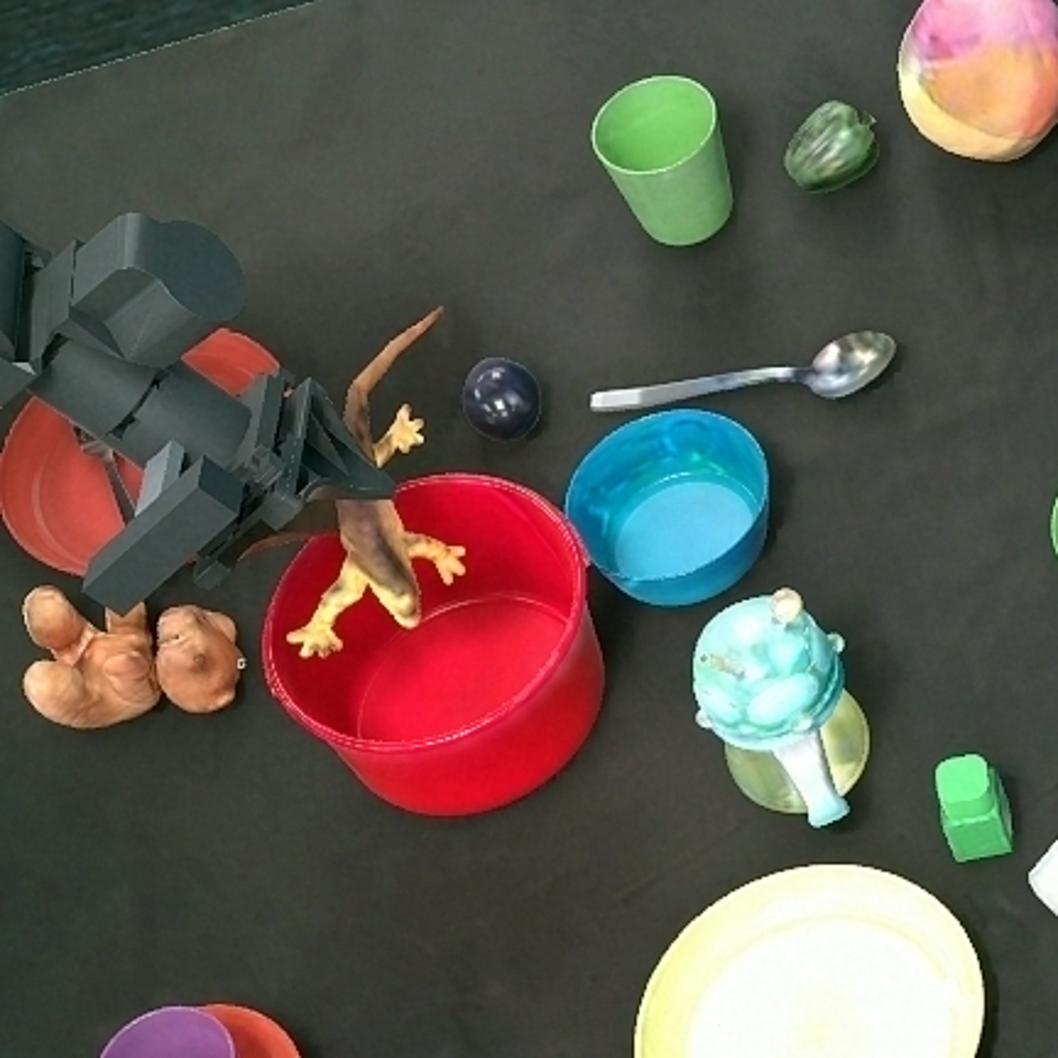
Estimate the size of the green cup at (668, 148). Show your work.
Actual size ≈ 9.9 cm
Opposite edges: (628, 85), (719, 228)
Size in pixels = sqrt((719 - 628)^2 + (228 - 85)^2) = 169 px
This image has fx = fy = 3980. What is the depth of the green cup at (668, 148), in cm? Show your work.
Depth = focal length * actual size / size in pixels = 3980 * 9.9 / 169 = 233.1 cm
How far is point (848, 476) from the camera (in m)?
2.25
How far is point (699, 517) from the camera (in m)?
2.25
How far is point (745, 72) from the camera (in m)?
2.45
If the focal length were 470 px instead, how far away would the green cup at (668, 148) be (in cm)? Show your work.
Depth = focal length * actual size / size in pixels = 470 * 9.9 / 169 = 27.5 cm
